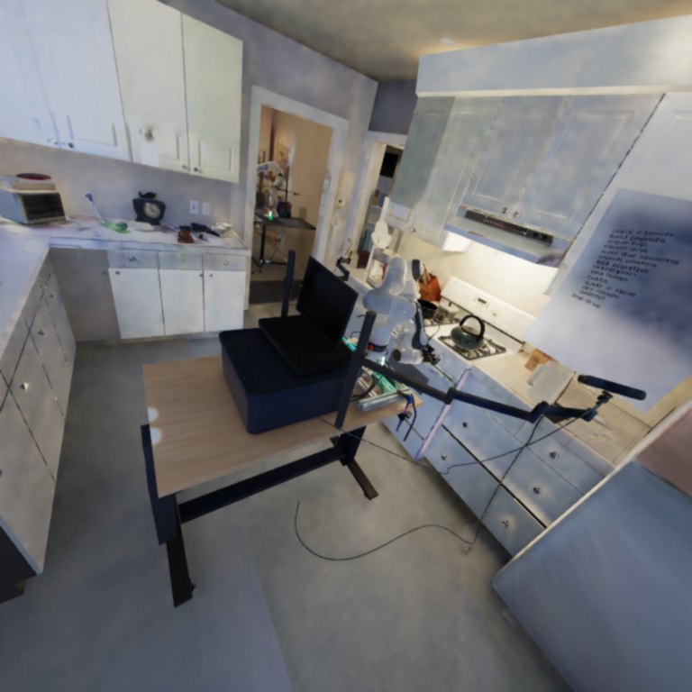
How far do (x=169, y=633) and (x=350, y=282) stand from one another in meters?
2.427

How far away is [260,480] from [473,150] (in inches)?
95.03

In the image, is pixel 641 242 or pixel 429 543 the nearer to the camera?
pixel 641 242

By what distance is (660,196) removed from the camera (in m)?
1.252

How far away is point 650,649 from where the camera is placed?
3.420ft

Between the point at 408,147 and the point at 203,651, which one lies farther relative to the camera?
the point at 408,147

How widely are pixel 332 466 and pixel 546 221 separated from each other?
197.2 cm

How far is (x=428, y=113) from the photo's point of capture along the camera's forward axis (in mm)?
2156

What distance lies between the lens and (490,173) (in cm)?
183.3

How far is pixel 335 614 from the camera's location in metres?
1.355

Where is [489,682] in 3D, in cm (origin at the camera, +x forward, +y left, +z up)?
(128.1, -62.9, -147.2)

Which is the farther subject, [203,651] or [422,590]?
[422,590]

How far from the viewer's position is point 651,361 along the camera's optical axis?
1.331m

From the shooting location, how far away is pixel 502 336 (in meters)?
2.109

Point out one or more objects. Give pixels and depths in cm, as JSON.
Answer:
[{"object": "dark rectangular container", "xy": [275, 405], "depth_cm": 102.1}, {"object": "cabinet door", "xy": [581, 179], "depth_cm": 147.0}, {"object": "cupboard door", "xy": [468, 131], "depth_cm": 191.8}, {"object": "dark green kettle", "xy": [459, 341], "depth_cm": 182.5}, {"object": "drawer", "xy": [508, 521], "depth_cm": 166.2}]

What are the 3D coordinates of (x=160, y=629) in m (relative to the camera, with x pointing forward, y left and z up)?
(1.193, 0.754, -1.154)

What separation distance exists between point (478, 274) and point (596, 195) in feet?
2.978

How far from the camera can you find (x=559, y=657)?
1.296 meters
